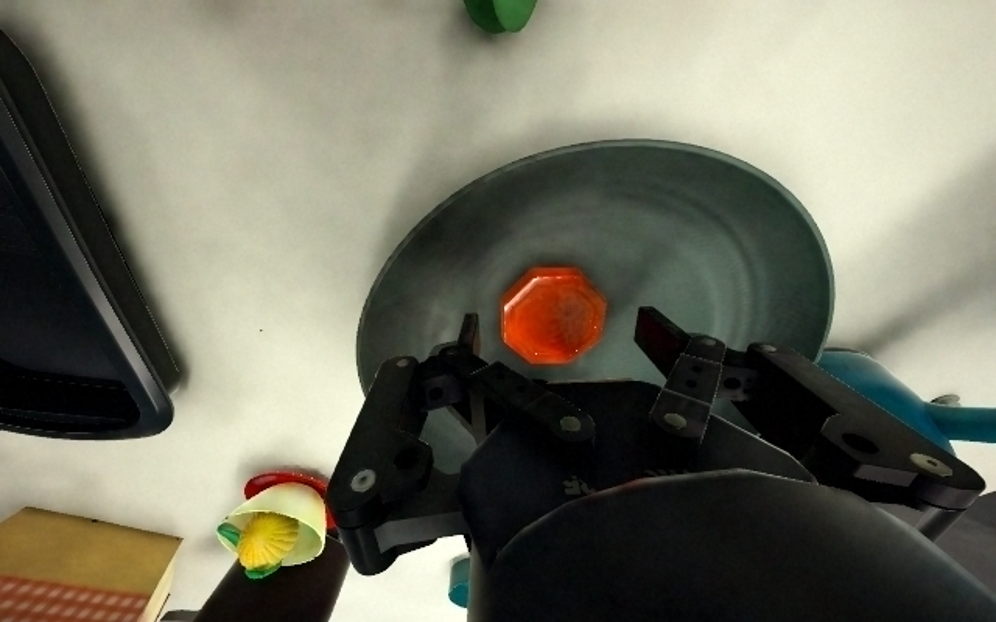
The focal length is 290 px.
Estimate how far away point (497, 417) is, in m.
0.100
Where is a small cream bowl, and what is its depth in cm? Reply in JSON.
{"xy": [279, 501], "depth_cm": 23.8}
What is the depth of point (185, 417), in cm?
23.1
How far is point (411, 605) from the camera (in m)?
0.470
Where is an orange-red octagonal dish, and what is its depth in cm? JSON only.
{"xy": [559, 297], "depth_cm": 16.0}
